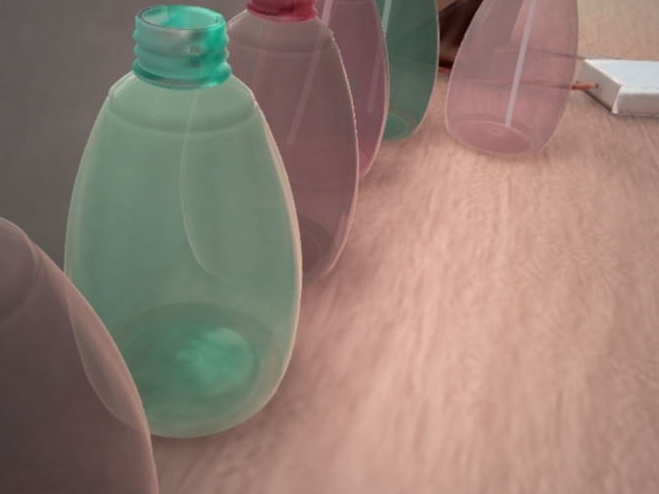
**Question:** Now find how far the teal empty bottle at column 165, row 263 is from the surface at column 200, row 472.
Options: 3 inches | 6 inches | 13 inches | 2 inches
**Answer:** 3 inches

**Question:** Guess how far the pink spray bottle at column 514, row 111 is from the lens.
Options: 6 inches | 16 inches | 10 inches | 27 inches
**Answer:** 16 inches

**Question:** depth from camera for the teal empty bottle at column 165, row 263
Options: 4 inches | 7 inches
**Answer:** 7 inches

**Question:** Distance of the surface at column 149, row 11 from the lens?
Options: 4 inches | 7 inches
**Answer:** 7 inches

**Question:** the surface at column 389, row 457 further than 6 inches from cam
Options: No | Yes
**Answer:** Yes

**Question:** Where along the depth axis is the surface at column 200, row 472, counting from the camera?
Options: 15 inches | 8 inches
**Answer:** 8 inches

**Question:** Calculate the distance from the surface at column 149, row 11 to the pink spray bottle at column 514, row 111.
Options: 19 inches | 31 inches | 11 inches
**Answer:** 11 inches

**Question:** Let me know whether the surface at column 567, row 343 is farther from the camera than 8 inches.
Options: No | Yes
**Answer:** Yes

